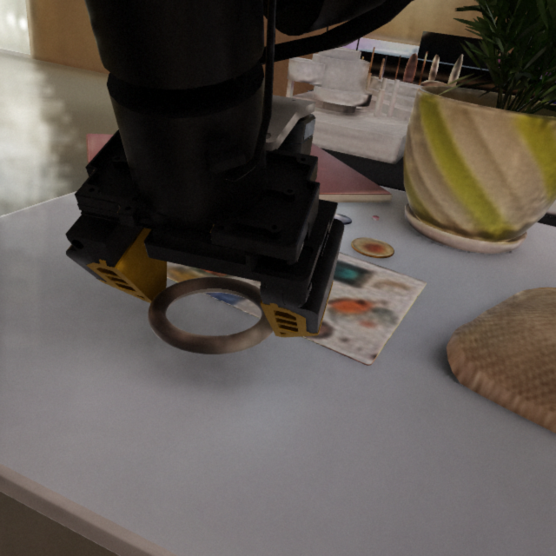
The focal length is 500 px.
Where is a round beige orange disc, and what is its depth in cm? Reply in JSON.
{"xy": [371, 251], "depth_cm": 51.4}
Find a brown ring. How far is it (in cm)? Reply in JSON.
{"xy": [201, 284], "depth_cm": 30.4}
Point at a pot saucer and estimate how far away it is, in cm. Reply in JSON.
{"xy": [438, 236], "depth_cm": 55.6}
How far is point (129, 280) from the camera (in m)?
0.25
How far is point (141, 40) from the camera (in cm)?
14.8
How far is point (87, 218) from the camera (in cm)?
23.6
